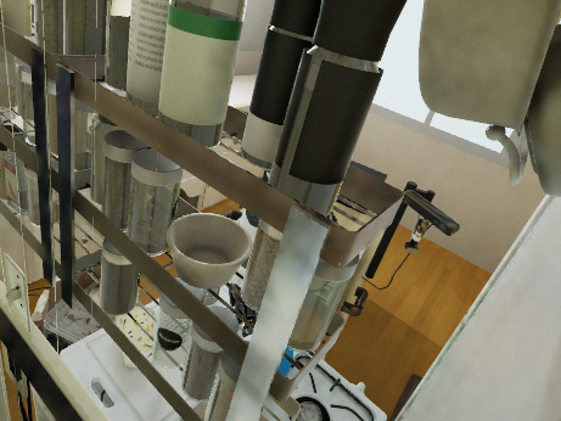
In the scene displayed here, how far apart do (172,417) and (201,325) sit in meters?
0.611

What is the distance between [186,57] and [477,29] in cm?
19.9

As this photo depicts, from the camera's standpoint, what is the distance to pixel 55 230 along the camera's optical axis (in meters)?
2.053

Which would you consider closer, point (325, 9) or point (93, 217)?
point (325, 9)

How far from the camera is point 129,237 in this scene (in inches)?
13.39

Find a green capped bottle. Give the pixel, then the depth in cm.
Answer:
(197,93), 25.1 cm

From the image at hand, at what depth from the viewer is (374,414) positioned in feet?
3.201

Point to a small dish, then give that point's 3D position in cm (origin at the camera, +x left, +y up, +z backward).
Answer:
(205, 247), at (7.6, -3.5, -37.7)

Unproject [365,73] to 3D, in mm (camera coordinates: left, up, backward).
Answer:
(-42, 69, -188)

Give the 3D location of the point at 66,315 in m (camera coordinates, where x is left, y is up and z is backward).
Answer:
(0.654, -0.316, -1.152)

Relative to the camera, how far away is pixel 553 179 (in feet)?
1.007

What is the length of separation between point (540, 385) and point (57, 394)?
0.603 meters

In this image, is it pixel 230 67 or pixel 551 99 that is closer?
pixel 230 67

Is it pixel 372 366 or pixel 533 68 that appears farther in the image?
pixel 372 366

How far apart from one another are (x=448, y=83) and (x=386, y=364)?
2295mm

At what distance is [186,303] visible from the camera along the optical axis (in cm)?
31.3

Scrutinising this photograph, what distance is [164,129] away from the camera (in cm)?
26.5

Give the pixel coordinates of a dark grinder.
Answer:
(342, 57)

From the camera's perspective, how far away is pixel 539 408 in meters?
0.262

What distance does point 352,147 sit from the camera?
216 mm
